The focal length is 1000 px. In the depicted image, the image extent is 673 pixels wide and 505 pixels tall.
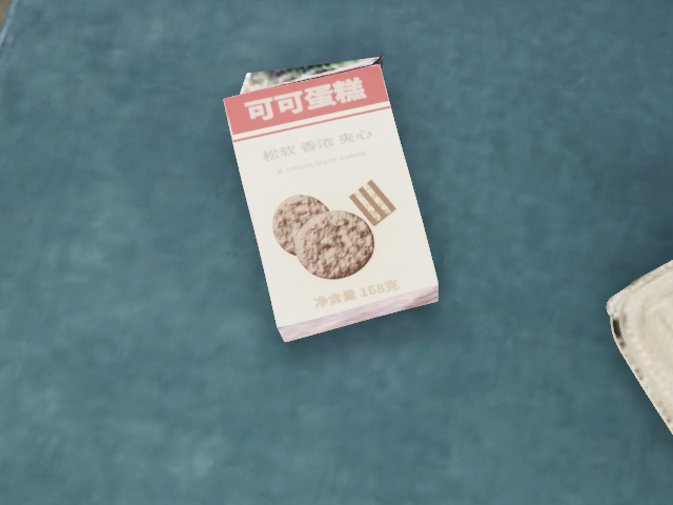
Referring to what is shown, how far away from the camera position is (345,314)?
0.60 meters

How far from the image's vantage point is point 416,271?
1.967ft

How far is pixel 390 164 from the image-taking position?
2.028 feet

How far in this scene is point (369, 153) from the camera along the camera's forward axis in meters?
0.62

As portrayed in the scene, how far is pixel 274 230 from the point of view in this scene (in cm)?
61.0

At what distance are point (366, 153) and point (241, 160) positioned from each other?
0.08 metres

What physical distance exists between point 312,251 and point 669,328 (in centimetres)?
21.3

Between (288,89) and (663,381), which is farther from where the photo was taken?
(288,89)

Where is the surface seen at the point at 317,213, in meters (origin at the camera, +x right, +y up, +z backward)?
(-0.012, 0.024, -0.612)

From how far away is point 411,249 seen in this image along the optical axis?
0.60 m

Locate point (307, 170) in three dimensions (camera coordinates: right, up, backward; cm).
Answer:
(-1.8, 5.0, -61.9)

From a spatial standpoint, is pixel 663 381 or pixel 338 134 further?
pixel 338 134

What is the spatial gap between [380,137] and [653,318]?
0.20m

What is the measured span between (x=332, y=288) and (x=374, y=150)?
91mm

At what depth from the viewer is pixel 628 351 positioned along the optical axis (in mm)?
594

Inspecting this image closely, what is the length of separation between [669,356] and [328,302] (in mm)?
201

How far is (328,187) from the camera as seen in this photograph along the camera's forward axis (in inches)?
24.24

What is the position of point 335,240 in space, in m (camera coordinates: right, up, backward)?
(0.000, 0.007, -0.607)

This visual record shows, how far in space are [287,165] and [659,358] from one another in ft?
0.82

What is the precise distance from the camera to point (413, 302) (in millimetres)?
625
